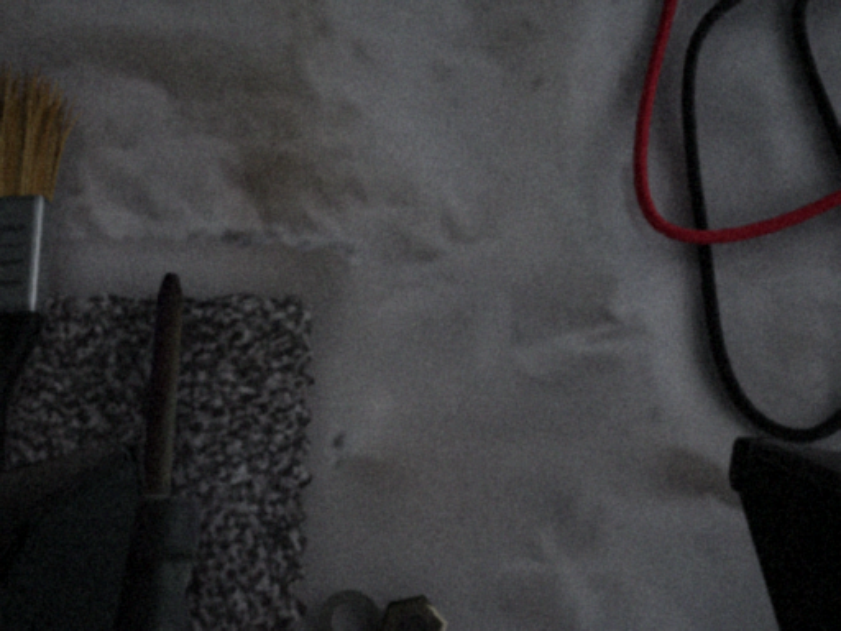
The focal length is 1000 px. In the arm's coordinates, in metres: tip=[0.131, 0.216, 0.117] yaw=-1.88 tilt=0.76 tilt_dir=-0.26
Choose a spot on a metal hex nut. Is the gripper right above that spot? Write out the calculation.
Metal hex nut: at (436, 617)
Going straight down, the gripper lands at: (429, 561)
Offset right in the image ≈ 0.000 m
Offset up in the image ≈ -0.011 m
Image right, in the arm's axes = (cos(yaw), sin(yaw)) = (cos(-1.88), sin(-1.88)) = (-0.304, -0.953)
Image up, in the arm's axes = (-sin(yaw), cos(yaw)) = (0.953, -0.304)
Move = offset right × image right + offset up × image up = 0.000 × (-0.304, -0.953) + (-0.011) × (0.953, -0.304) = (-0.010, 0.003) m
Target = tip + move = (0.131, 0.216) + (-0.010, 0.003) = (0.121, 0.219) m
Distance to move = √((-0.010)² + 0.003²) = 0.010 m
Lined up (within 0.02 m)? 0.010 < 0.02, so yes
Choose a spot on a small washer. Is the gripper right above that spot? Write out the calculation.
Small washer: at (340, 595)
Going straight down, the gripper lands at: (429, 561)
Offset right in the image ≈ -0.020 m
Offset up in the image ≈ -0.007 m
Image right, in the arm's axes = (cos(yaw), sin(yaw)) = (cos(-1.88), sin(-1.88)) = (-0.304, -0.953)
Image up, in the arm's axes = (-sin(yaw), cos(yaw)) = (0.953, -0.304)
Move = offset right × image right + offset up × image up = -0.020 × (-0.304, -0.953) + (-0.007) × (0.953, -0.304) = (-0.001, 0.021) m
Target = tip + move = (0.131, 0.216) + (-0.001, 0.021) = (0.130, 0.237) m
Distance to move = √((-0.001)² + 0.021²) = 0.021 m
Lined up (within 0.02 m)? 0.021 ≥ 0.02, so no
